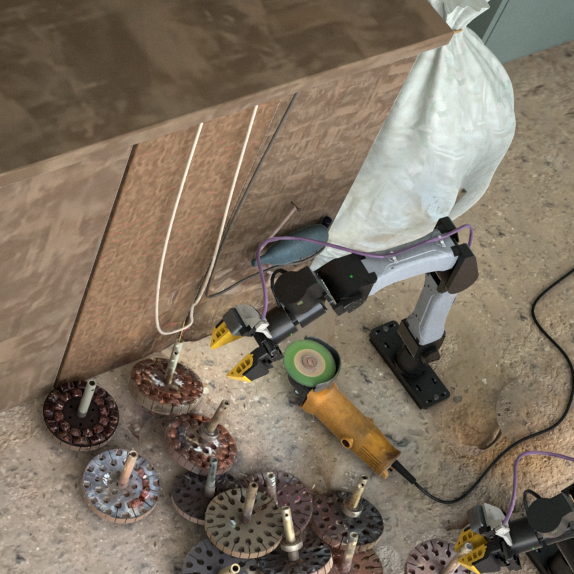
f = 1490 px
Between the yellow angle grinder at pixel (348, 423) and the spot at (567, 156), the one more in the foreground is the yellow angle grinder at pixel (348, 423).
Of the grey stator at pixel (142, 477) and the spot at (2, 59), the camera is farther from the grey stator at pixel (142, 477).
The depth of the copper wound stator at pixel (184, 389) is 2.8 meters.
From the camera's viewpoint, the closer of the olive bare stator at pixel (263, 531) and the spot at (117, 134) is the spot at (117, 134).
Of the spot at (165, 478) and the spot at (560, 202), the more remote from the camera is the spot at (560, 202).
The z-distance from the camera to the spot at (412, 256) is 2.5 meters.
